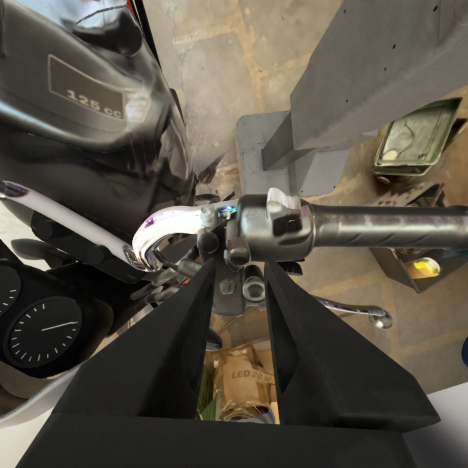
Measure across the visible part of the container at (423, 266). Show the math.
Actual size ≈ 13.1 cm
Edges: (422, 257), (425, 277)
Size in the image = √((425 - 422)² + (277 - 257)²) = 20 px
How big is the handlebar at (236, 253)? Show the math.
Actual size ≈ 1.8 cm
Edges: (228, 243), (246, 264)
Size in the image = √((246 - 228)² + (264 - 243)²) = 28 px
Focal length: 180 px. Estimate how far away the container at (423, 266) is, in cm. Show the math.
Distance = focal length · actual size / size in the image = 180 · 13.1 / 20 = 117.9 cm
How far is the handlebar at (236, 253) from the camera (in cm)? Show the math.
Distance = focal length · actual size / size in the image = 180 · 1.8 / 28 = 11.6 cm
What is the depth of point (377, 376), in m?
0.037
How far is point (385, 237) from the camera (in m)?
0.131
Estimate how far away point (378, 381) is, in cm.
3.6
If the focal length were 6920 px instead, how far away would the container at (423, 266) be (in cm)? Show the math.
Distance = focal length · actual size / size in the image = 6920 · 13.1 / 20 = 4532.6 cm
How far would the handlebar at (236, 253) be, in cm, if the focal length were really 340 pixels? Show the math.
Distance = focal length · actual size / size in the image = 340 · 1.8 / 28 = 21.9 cm
